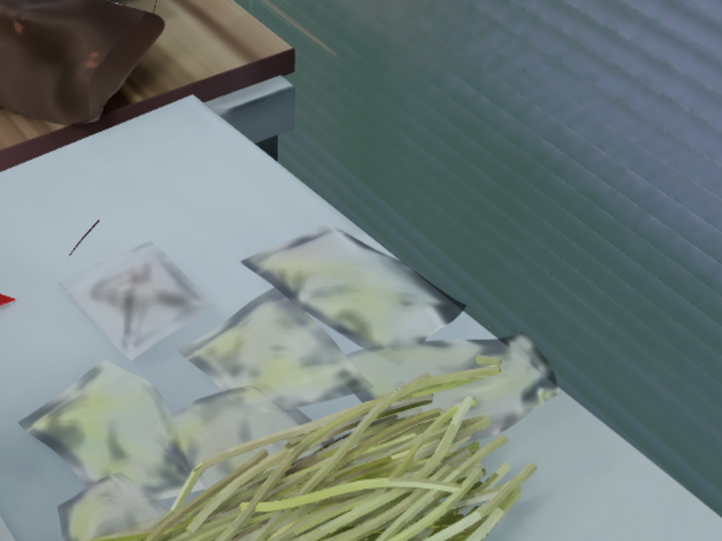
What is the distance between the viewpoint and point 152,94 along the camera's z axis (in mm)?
875

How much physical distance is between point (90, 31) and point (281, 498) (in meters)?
0.442

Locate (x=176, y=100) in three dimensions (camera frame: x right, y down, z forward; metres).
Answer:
(-0.151, -0.139, 0.888)

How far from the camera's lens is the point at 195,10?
975mm

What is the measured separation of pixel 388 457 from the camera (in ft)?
1.842

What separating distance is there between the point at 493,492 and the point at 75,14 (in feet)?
1.655

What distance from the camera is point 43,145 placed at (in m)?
0.833

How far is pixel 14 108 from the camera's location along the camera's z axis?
2.762 feet

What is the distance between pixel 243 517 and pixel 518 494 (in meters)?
0.144

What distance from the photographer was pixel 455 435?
568mm

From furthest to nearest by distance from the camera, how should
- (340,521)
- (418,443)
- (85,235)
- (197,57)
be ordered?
1. (197,57)
2. (85,235)
3. (418,443)
4. (340,521)

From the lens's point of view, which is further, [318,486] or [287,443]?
[287,443]

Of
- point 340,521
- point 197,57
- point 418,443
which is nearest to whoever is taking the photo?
point 340,521

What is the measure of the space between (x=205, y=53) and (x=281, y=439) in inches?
17.70

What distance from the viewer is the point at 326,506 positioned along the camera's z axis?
54.4 centimetres

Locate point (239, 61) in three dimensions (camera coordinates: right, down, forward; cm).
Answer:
(-10.2, -17.6, 91.7)

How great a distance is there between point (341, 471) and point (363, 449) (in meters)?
0.017

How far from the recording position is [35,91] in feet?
2.771

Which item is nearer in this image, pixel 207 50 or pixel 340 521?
pixel 340 521

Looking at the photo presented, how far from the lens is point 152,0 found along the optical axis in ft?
3.229

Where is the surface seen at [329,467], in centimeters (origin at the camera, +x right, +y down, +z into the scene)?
(-1.6, 9.9, 55.0)

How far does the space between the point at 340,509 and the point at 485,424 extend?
0.299 feet

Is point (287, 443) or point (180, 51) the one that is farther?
point (180, 51)
